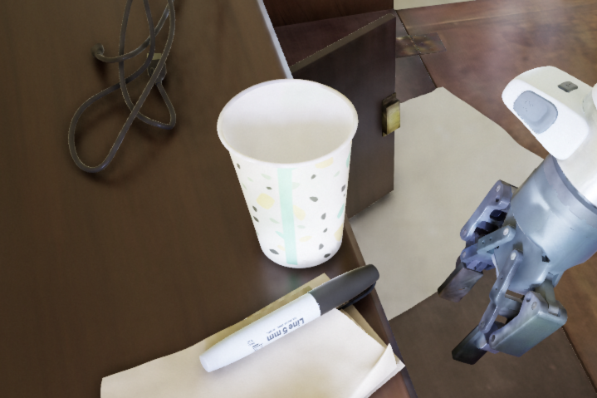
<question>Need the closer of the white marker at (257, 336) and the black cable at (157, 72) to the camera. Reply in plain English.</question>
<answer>In this photo, of the white marker at (257, 336) and the black cable at (157, 72), the one closer to the camera is the white marker.</answer>
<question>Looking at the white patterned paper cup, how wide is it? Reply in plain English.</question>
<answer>The real width of the white patterned paper cup is roughly 77 mm.</answer>
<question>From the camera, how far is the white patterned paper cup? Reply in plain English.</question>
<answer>The camera is separated from the white patterned paper cup by 696 mm.</answer>
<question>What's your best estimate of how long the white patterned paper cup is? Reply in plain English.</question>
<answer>Measured end to end, the white patterned paper cup is approximately 126 mm.</answer>
